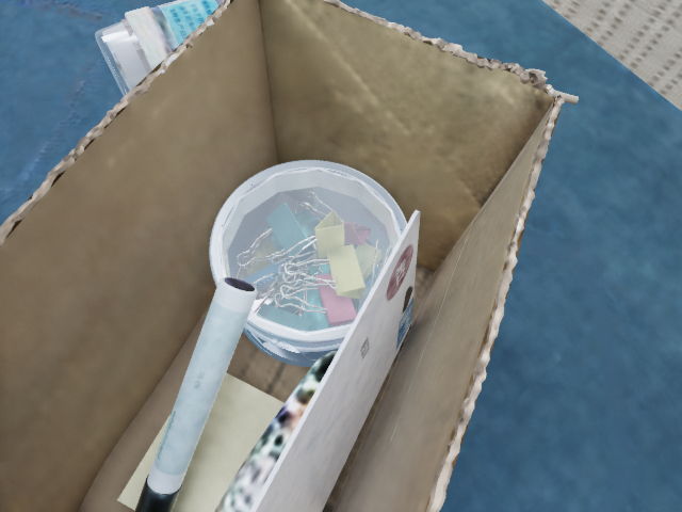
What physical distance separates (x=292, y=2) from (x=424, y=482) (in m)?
0.174

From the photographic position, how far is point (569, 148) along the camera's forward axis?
341mm

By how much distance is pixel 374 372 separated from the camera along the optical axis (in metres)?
0.208

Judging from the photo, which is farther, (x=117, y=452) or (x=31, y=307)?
(x=117, y=452)

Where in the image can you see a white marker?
(230, 313)

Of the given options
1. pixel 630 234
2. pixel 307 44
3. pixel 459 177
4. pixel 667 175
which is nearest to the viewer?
pixel 307 44

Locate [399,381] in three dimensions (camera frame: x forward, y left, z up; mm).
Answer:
(207, -28, -61)

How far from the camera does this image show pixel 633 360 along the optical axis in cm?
27.1

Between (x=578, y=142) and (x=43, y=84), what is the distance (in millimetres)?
427

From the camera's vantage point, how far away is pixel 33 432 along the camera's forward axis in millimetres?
159

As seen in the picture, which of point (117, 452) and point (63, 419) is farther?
point (117, 452)

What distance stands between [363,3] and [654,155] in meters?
0.285

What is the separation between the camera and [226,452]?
0.222 meters

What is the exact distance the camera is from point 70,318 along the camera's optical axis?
0.488 ft

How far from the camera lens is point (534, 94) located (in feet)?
0.499

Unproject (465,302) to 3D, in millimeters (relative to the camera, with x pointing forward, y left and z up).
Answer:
(148, -43, -16)

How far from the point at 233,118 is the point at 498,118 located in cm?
11.6

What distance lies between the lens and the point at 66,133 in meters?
0.313
